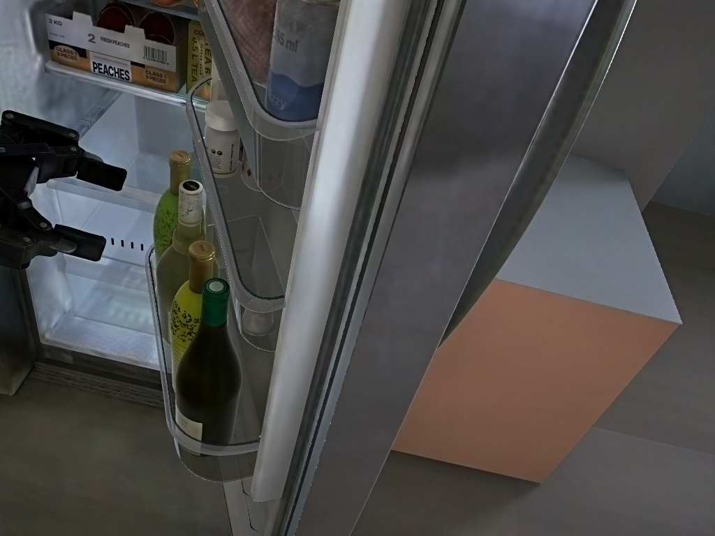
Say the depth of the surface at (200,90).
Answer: Roughly 118cm.
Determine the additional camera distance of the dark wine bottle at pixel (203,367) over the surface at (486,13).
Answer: Roughly 31cm.
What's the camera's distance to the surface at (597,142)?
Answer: Roughly 156cm.
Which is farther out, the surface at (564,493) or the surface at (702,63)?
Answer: The surface at (564,493).
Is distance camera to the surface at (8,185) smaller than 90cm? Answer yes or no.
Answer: Yes.
